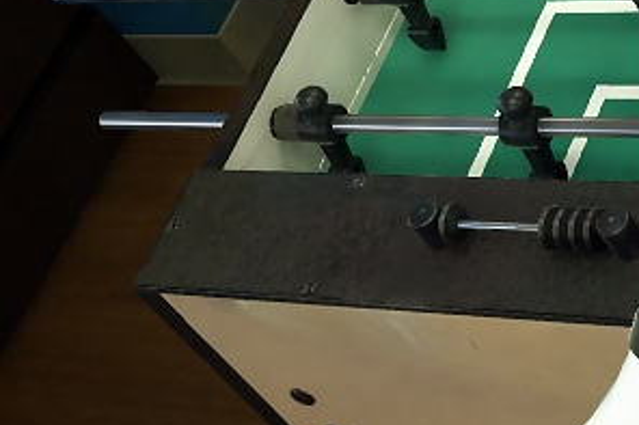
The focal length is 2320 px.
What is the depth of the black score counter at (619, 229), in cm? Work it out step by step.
Actual size ≈ 3.9 cm
Endpoints: (606, 211), (638, 257)
Size in the image = sqrt((638 - 606)^2 + (257 - 211)^2) = 56 px
Distance from the camera = focal length * actual size / size in the image = 2320 * 3.9 / 56 = 161.6 cm
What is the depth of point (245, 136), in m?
1.921
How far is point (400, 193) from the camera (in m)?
1.770
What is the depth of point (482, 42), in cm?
202.5
